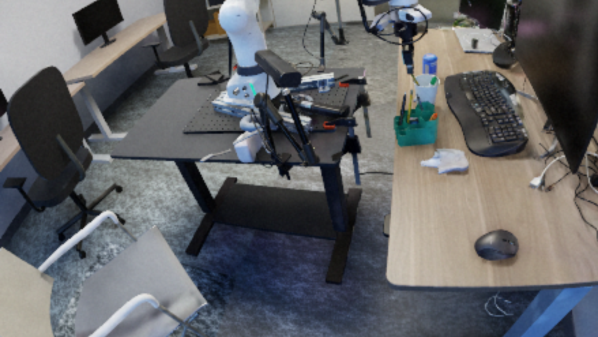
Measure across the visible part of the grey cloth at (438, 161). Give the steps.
Actual size: about 13.5 cm
Opposite edges: (421, 161), (468, 161)
Size in the image = 468 - 421 = 47 px
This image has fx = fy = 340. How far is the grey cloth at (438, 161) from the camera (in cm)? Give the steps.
Distance from the camera = focal length * actual size / size in the image = 340 * 13.5 / 47 = 97.7 cm
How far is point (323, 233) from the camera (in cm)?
166.7
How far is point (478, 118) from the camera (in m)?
1.03
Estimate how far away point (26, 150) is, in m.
1.17
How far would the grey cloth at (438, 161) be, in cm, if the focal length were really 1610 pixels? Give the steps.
Distance from the camera = focal length * actual size / size in the image = 1610 * 13.5 / 47 = 462.4 cm
